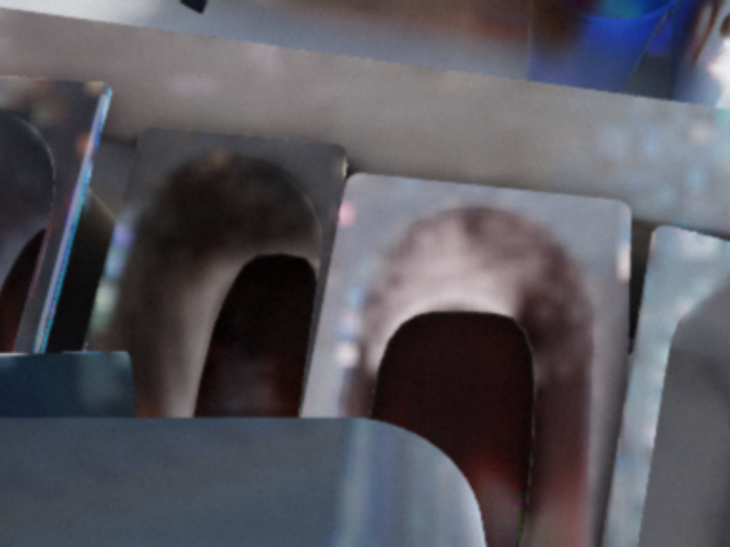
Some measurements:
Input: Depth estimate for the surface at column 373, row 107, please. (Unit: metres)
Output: 0.266 metres.
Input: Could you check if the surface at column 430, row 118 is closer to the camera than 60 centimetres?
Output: Yes.
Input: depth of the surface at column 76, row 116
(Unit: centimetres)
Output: 25.2 centimetres.
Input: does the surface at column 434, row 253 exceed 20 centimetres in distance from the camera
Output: Yes.
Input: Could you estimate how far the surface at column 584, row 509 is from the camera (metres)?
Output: 0.206 metres.
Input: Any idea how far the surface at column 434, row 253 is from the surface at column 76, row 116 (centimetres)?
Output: 14.6 centimetres.
